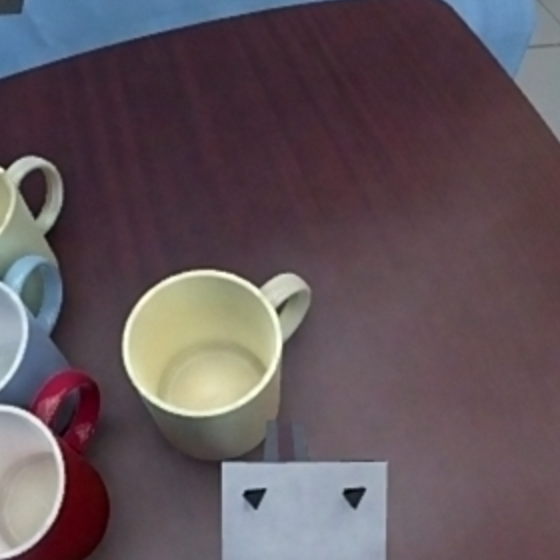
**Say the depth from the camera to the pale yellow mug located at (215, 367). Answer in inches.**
Approximately 15.5 inches.

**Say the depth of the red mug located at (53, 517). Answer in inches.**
Approximately 10.5 inches.

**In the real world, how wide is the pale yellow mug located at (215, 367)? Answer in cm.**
Approximately 8.3 centimeters.

